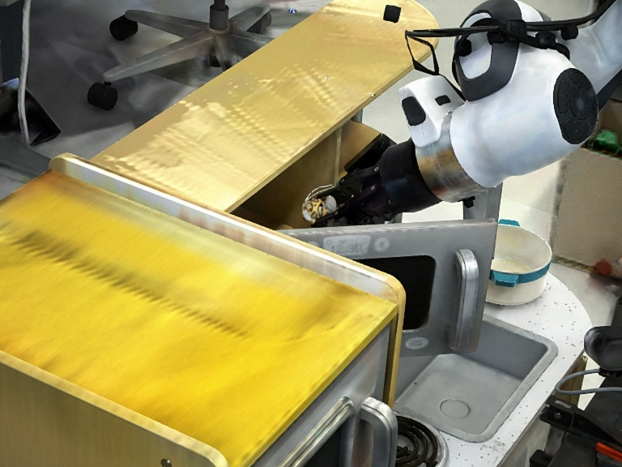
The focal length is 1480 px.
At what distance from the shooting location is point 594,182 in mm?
3052

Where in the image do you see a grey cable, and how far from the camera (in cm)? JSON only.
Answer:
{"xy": [594, 391], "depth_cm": 160.2}

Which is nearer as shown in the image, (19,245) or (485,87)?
(19,245)

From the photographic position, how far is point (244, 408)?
114.4 cm

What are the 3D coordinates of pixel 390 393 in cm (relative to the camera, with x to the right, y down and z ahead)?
(7.2, 14.4, 132.6)

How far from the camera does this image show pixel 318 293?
1.28m

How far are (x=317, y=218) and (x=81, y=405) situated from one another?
1.797 feet

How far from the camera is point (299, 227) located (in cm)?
172.1

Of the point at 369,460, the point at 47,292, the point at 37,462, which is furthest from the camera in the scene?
the point at 369,460

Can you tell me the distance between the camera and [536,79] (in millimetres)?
1394

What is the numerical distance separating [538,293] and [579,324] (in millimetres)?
74

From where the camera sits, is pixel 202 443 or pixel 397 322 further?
pixel 397 322

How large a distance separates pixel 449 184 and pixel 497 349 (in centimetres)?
59.6

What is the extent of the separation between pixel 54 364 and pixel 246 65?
600 millimetres

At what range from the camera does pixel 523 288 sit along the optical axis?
2.02 m

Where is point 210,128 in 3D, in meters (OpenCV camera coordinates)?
(-0.105, -0.110, 1.551)

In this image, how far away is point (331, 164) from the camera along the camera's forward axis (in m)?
1.65

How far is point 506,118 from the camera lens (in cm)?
140.3
